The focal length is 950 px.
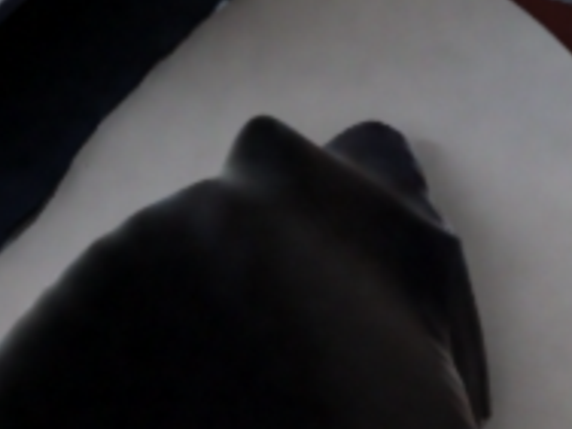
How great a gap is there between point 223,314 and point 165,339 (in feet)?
0.063

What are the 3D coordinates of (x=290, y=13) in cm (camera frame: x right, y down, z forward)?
(0.2, -12.4, 59.2)

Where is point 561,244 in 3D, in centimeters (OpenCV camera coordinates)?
(12.4, 1.4, 45.3)

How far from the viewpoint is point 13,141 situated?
0.502 m

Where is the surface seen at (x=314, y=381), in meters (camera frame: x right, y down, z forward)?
(0.007, 0.042, 0.241)

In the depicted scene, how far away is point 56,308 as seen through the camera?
0.235 meters

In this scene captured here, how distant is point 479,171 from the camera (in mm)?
489

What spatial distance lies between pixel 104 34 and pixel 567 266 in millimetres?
298

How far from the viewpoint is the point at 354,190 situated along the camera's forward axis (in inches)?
14.90

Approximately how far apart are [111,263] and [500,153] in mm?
297

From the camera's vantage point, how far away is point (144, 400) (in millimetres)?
215

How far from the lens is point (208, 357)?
229mm

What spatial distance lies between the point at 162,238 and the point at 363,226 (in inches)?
4.78

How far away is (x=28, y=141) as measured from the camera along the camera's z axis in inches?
19.76

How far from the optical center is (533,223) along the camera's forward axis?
463 mm

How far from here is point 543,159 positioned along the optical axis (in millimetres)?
494
